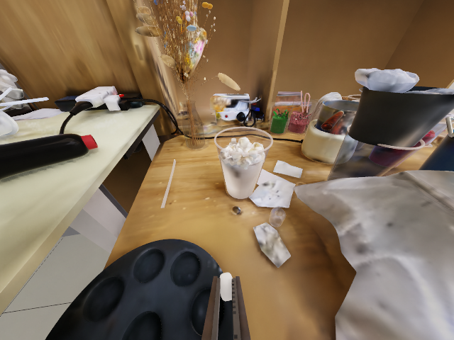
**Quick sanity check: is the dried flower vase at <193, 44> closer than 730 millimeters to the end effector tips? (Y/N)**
Y

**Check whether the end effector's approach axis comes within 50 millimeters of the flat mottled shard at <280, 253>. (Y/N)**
N

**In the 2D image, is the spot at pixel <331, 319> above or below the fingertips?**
Below

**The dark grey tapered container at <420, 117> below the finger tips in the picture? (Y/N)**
N

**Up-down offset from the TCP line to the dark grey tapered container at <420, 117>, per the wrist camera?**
Up 172 millimeters

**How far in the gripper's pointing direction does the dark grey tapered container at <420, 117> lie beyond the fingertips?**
31 millimeters

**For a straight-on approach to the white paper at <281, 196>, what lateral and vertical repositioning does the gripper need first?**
Right 107 millimeters, up 60 millimeters

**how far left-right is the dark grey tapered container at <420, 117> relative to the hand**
Right 236 millimeters

